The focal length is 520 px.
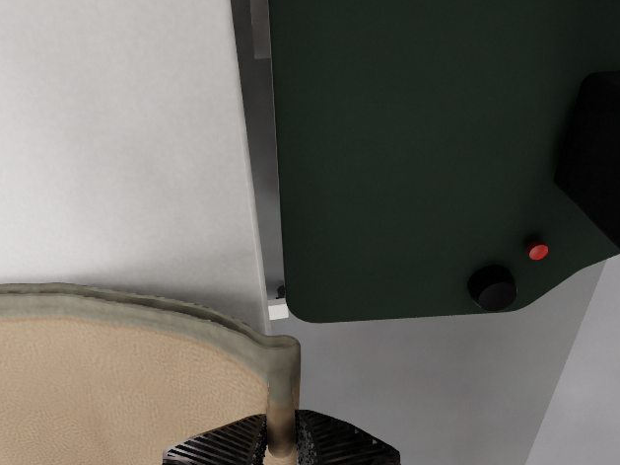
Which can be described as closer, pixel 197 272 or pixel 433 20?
pixel 197 272

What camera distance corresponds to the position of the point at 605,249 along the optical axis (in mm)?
816

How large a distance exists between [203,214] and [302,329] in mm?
1131

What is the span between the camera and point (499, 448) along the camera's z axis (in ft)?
5.376

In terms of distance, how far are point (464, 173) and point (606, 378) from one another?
42.72 inches

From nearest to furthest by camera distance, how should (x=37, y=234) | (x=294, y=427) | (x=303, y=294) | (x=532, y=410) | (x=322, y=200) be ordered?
(x=294, y=427) < (x=37, y=234) < (x=322, y=200) < (x=303, y=294) < (x=532, y=410)

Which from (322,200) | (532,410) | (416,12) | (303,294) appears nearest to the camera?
(416,12)

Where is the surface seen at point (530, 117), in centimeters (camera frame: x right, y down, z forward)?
(27.3, -13.9, 69.3)

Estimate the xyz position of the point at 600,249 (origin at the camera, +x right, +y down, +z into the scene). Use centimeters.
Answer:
(42.9, 2.8, 81.5)

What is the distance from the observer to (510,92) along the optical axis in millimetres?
673

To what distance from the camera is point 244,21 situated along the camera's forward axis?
91.2 centimetres

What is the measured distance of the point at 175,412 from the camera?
0.765 feet

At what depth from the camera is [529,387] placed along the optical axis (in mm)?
1483

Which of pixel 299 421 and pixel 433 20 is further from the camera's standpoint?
pixel 433 20

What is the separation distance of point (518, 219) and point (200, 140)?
2.216ft

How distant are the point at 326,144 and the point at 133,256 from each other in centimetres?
50.0

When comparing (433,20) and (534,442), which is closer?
(433,20)

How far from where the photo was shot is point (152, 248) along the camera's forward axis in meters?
0.209

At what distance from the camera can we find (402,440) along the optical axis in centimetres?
158.9

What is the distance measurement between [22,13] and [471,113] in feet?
1.969

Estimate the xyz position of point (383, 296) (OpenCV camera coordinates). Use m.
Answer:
(0.115, 0.104, 0.832)

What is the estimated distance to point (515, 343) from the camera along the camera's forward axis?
4.530ft

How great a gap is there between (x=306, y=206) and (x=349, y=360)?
2.485 ft
